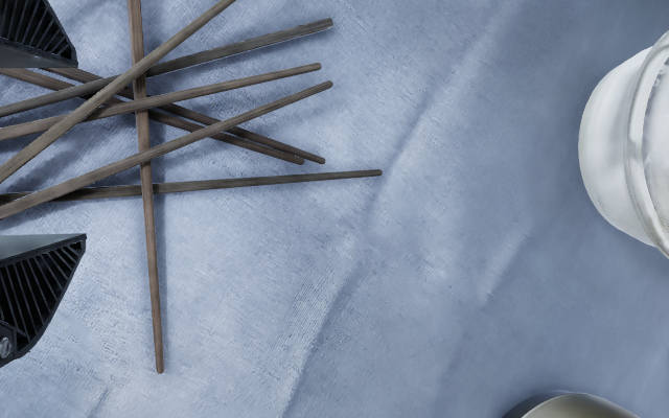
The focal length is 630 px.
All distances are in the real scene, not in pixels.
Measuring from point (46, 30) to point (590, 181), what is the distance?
0.412m

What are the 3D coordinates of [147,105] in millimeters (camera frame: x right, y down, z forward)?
(-97, -54, 329)

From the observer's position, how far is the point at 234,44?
0.359 m

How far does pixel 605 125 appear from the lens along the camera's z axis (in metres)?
0.449

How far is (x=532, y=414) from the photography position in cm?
46.3

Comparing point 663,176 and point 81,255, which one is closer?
point 81,255

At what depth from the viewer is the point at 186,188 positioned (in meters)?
0.357

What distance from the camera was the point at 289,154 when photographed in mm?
386

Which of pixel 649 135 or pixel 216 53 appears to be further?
pixel 649 135

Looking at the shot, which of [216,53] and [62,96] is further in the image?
[216,53]

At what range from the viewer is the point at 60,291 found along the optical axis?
6.73 inches

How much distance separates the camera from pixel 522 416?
466 mm

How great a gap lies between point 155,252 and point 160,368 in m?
0.067

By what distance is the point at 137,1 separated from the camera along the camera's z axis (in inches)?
12.77

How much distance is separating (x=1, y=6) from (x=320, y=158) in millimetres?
259

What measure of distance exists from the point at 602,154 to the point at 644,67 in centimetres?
6.6

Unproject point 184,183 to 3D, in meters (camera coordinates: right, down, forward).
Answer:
(-0.084, -0.014, 0.356)
